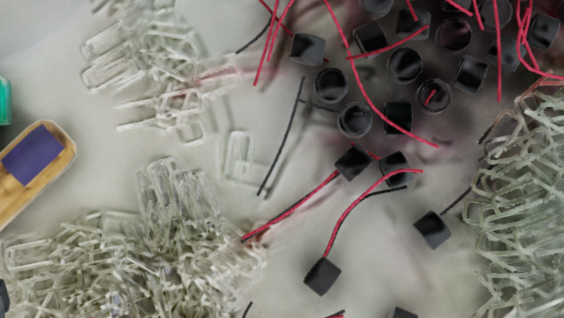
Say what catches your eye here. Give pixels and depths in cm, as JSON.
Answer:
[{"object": "black buzzer", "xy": [428, 225], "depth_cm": 30.3}]

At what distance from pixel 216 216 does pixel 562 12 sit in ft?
0.458

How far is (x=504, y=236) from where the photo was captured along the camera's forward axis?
29.8cm

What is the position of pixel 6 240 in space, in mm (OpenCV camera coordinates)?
(-95, 28, 311)

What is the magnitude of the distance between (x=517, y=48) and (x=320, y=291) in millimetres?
104

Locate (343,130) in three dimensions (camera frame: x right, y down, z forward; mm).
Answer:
(21, -10, 308)

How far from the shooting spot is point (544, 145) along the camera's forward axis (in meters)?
0.303

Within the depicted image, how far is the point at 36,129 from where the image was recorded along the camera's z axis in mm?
300

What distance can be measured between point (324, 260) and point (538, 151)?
83 millimetres

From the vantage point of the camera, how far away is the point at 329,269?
0.302 meters

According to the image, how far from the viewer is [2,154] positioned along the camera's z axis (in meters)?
0.301

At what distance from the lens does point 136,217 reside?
311 mm

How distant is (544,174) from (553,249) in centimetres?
2.5

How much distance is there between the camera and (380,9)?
311mm

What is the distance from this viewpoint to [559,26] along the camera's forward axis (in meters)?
0.308

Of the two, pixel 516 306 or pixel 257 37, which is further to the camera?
pixel 257 37
